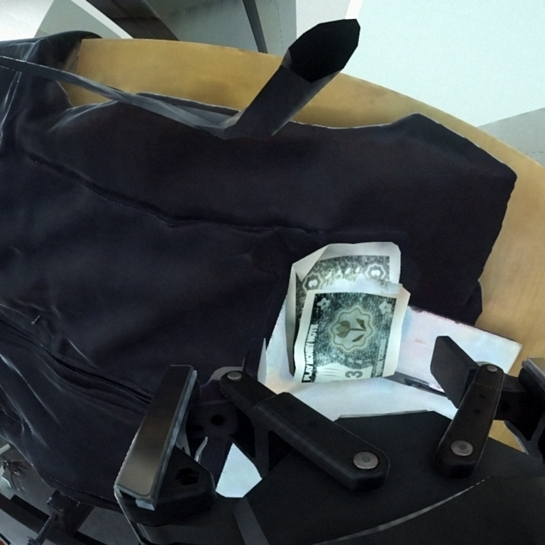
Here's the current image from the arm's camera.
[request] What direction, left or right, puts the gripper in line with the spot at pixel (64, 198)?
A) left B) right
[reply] A
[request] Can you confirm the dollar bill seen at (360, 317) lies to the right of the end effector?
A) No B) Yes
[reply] B
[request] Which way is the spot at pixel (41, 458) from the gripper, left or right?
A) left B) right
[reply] A
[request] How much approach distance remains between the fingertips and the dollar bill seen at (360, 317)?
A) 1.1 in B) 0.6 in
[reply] A
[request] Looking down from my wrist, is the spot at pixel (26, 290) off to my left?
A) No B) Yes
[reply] B
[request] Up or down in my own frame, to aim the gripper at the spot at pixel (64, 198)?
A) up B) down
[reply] A
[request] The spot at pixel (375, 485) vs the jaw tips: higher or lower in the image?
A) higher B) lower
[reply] B
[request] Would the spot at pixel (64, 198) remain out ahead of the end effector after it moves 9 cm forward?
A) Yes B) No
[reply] B
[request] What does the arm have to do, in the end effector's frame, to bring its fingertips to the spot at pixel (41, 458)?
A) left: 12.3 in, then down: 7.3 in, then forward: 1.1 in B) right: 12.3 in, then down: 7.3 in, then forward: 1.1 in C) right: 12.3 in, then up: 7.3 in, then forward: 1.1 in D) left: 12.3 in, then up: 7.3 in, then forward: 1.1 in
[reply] A
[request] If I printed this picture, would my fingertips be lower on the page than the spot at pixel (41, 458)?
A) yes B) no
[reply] B
